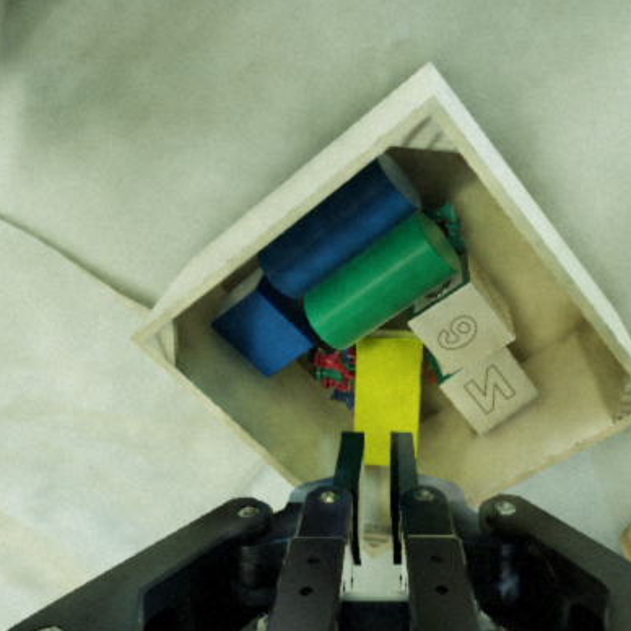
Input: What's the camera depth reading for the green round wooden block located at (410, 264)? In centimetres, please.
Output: 22
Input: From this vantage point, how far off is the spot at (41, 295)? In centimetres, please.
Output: 29
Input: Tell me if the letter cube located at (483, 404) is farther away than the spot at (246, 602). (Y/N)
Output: Y
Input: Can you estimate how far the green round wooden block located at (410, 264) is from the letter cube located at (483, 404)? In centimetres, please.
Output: 7
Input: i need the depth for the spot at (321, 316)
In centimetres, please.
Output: 23
